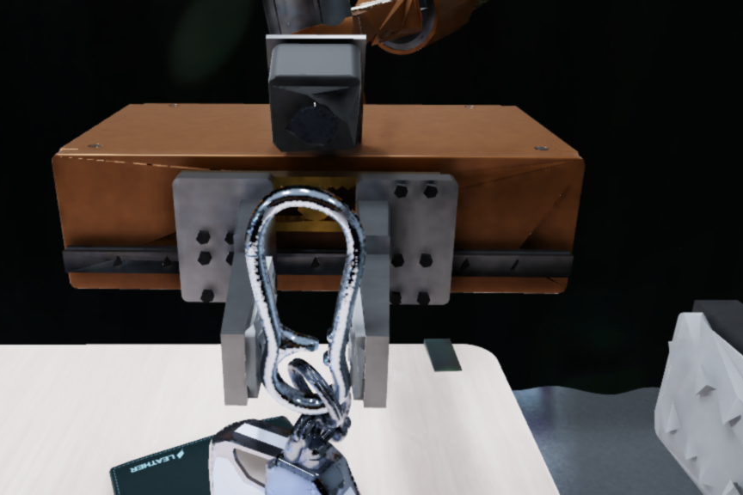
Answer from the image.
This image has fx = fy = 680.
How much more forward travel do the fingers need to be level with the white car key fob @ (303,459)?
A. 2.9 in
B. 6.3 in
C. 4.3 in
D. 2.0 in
D. 2.0 in

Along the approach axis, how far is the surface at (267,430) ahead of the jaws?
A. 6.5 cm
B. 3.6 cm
A. 6.5 cm

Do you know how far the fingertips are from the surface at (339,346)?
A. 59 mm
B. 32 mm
A. 59 mm

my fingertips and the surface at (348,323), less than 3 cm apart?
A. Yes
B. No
B. No

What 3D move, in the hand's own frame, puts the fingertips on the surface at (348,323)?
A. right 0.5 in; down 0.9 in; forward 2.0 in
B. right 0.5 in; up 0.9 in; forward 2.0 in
A. right 0.5 in; down 0.9 in; forward 2.0 in

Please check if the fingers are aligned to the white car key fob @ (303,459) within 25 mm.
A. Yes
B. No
B. No

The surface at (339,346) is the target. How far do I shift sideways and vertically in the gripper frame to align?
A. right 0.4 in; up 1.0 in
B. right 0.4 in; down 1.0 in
B. right 0.4 in; down 1.0 in

